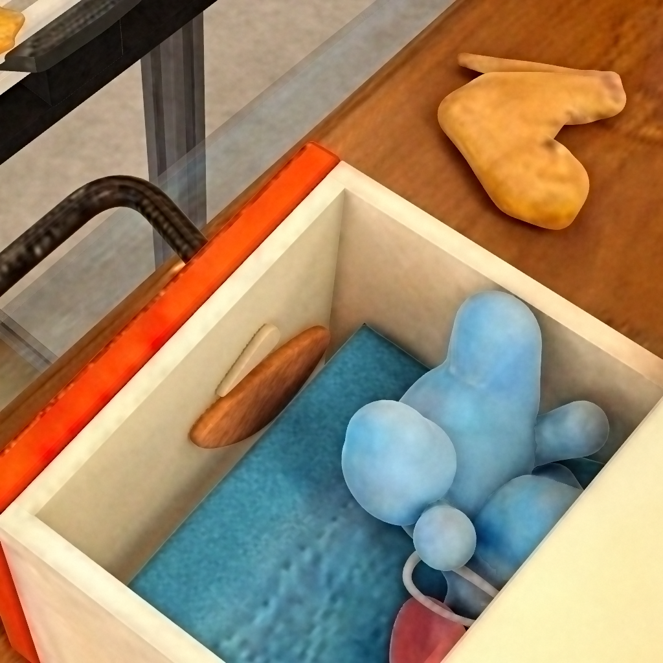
In camera coordinates, the orange toy at pixel [518, 100] has a depth of 414 millimeters.
The point at [536, 92] sits deeper in the scene than the point at [157, 410], by 127 millimeters.
The Euclidean distance from the orange toy at pixel [518, 100] to the point at [57, 436] measures 196 millimeters.
Looking through the camera, the point at [291, 557] is about 308 millimeters away.
The z-distance from the camera to the point at [57, 436] is 276 millimeters.
In camera coordinates, the point at [48, 596] has a depth of 280 millimeters.
Of the point at [334, 402] and the point at [593, 186], the more remote from the camera is the point at [593, 186].
